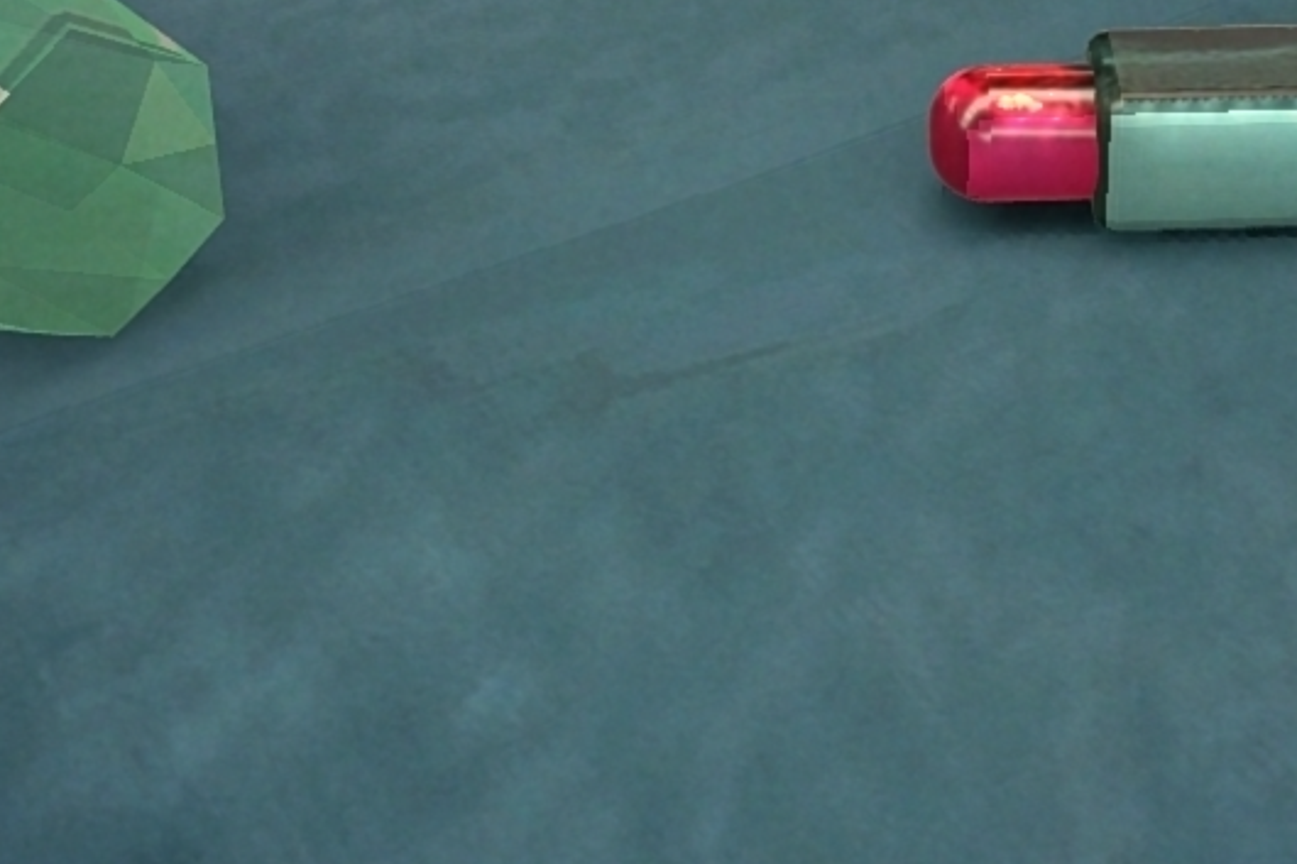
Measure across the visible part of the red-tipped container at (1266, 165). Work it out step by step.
True span ≈ 4.6 cm
Edge pixels: (1256, 24), (1261, 227)
Span in pixels = √((1261 - 1256)² + (227 - 24)²) = 203 px
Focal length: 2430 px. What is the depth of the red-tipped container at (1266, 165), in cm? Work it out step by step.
Depth = focal length · true span / span in pixels = 2430 · 4.6 / 203 = 55.1 cm
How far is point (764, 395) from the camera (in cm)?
49.9
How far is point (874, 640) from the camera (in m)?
0.44
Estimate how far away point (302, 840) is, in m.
0.40
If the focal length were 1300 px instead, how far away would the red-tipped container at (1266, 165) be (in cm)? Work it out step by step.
Depth = focal length · true span / span in pixels = 1300 · 4.6 / 203 = 29.5 cm
